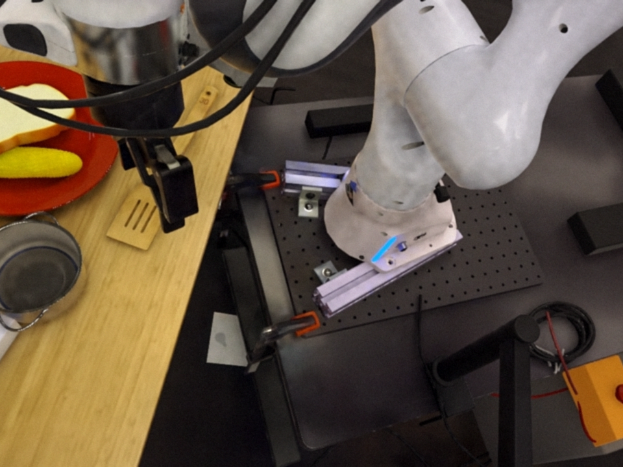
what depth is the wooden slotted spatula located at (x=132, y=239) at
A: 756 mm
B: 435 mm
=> A
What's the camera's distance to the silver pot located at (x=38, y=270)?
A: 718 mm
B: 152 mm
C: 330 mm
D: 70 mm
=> A
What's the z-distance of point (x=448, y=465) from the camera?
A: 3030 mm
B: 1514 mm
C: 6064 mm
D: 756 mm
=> B
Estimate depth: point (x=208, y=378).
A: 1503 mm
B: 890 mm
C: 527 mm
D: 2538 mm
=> A
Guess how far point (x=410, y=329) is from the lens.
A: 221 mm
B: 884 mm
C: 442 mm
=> B
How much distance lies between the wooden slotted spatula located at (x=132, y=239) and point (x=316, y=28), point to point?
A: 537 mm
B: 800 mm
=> A
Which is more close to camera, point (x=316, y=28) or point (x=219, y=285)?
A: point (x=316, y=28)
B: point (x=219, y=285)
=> A
